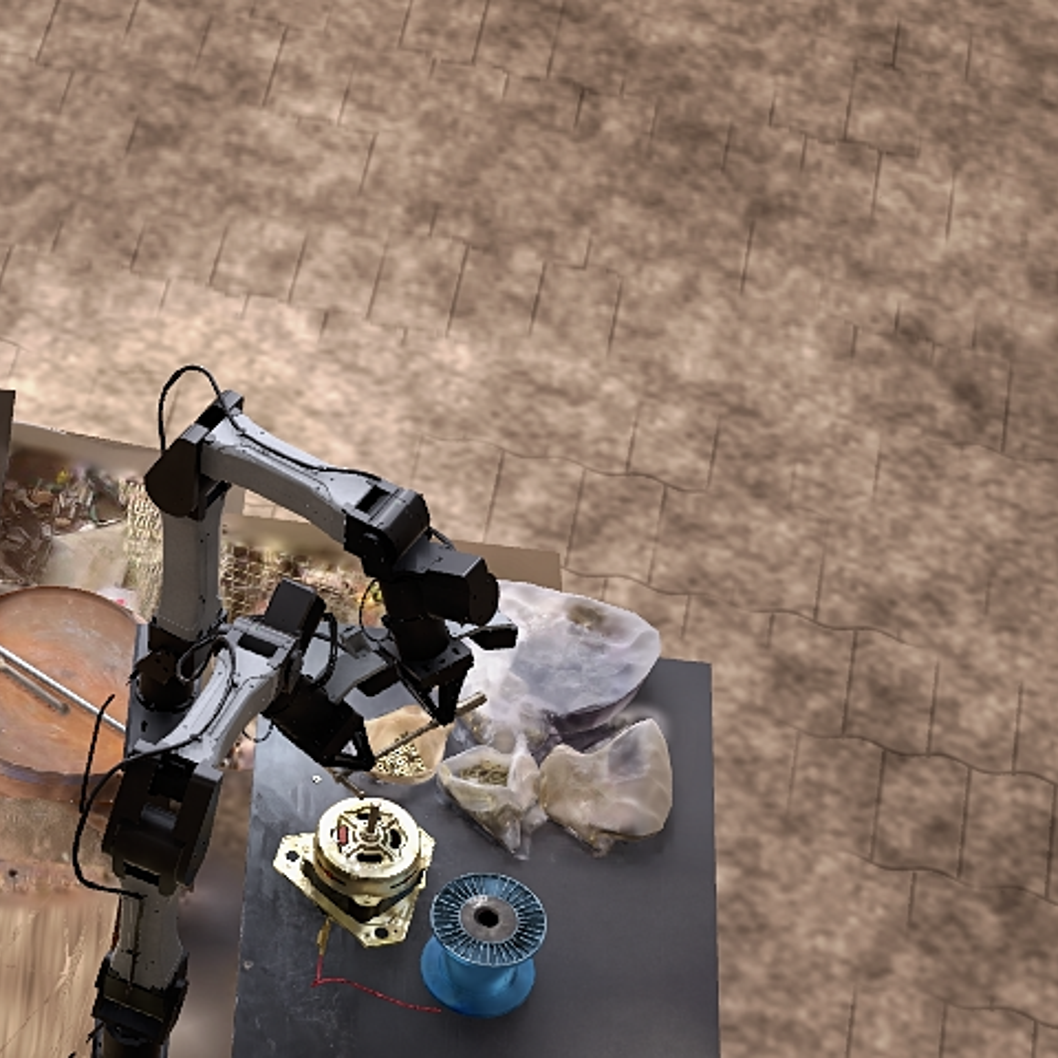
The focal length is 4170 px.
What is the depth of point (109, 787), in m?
5.09
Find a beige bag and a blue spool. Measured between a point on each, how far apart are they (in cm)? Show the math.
Beige bag: at (638, 759), depth ≈ 468.4 cm
Blue spool: at (483, 962), depth ≈ 441.6 cm
Difference across the image ≈ 26.8 cm
Depth difference = 468.4 − 441.6 = 26.8 cm
Distance = √(difference across the image² + depth difference²) = √(26.8² + 26.8²) = 37.9 cm
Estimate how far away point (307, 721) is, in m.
4.33
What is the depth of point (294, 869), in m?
4.55
